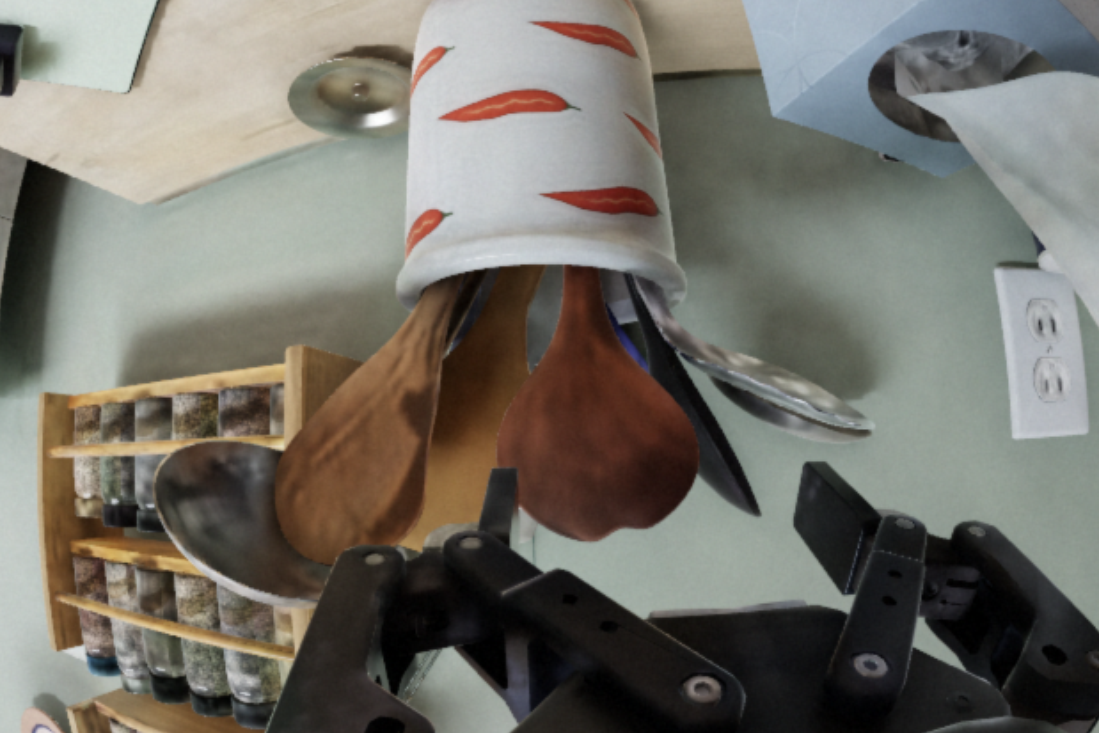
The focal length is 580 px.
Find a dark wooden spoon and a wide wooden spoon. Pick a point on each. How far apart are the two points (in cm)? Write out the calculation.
Dark wooden spoon: pixel (592, 462), depth ≈ 18.0 cm
Wide wooden spoon: pixel (375, 487), depth ≈ 21.6 cm
Gap in the image plane ≈ 7.9 cm
Depth gap = 21.6 - 18.0 = 3.6 cm
Total distance = sqrt(gap in the image plane^2 + depth gap^2) = sqrt(7.9^2 + 3.6^2) = 8.7 cm
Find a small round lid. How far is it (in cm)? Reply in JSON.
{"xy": [359, 91], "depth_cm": 32.9}
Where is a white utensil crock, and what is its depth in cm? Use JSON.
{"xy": [512, 149], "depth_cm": 22.3}
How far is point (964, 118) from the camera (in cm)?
12.2
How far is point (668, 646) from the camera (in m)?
0.08
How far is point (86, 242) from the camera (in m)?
0.51
